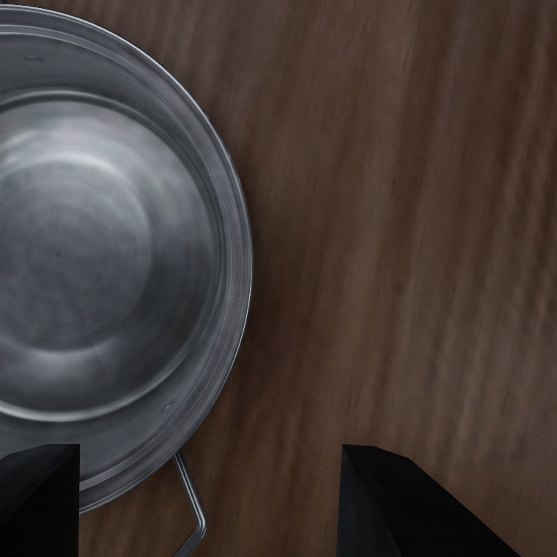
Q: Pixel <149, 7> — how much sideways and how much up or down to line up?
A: 1.9 centimetres to the left; 10.3 centimetres up.
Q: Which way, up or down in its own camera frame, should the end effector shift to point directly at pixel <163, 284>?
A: Up.
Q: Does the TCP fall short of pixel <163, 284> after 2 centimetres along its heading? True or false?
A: True.
